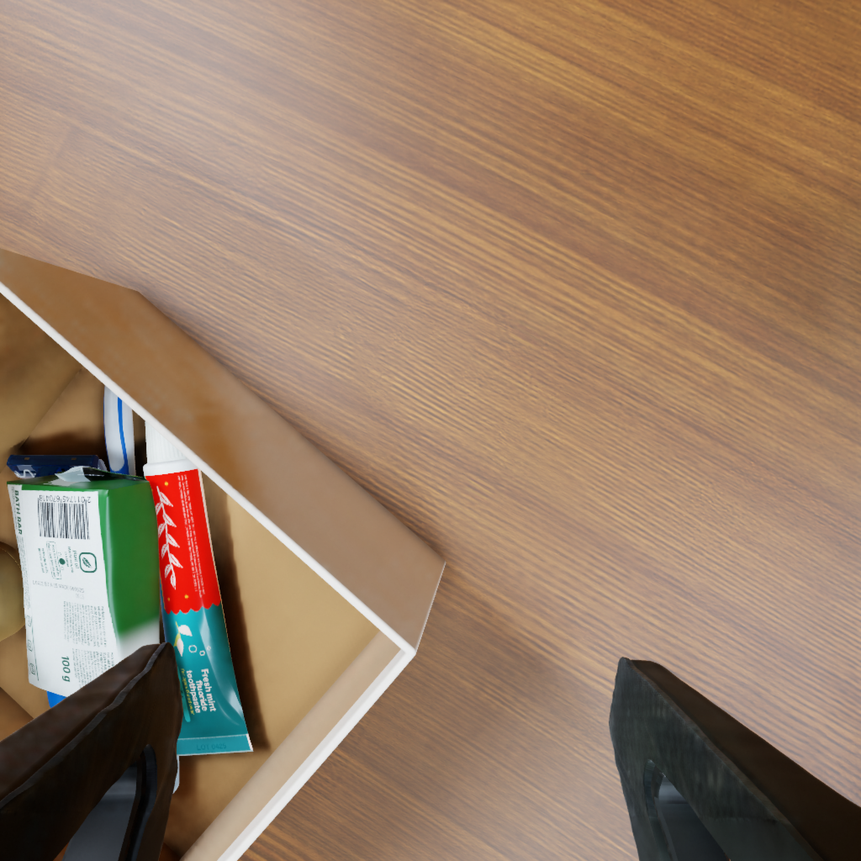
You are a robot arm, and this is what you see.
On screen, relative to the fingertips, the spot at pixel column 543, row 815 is lower.
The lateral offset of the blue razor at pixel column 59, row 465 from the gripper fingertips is 0.157 metres to the left.
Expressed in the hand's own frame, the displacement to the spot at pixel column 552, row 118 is 0.052 metres to the right, 0.081 metres up and 0.226 metres forward.
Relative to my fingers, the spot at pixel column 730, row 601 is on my right.
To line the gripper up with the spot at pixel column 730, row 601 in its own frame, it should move 0.124 metres to the right and 0.098 metres down.
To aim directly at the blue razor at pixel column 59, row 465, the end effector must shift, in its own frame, down.
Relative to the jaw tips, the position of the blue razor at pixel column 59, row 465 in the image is higher.
